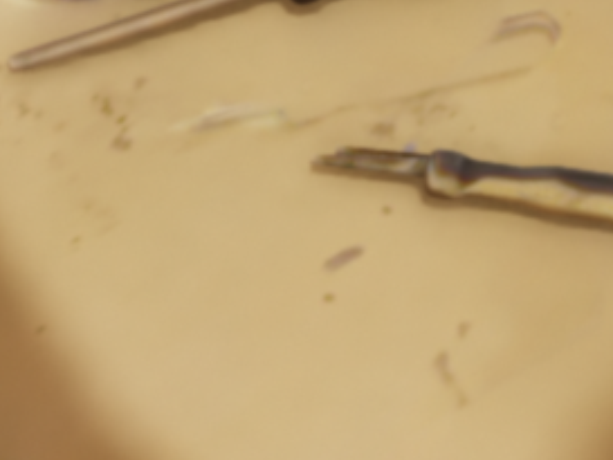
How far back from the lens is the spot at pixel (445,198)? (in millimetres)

458

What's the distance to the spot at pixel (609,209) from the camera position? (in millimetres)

444

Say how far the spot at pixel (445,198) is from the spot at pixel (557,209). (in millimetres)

33

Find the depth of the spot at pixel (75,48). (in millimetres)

499

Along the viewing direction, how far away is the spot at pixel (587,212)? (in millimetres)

447

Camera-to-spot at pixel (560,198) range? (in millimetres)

447

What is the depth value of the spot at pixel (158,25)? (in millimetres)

500

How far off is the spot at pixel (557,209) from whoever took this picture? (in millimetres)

449

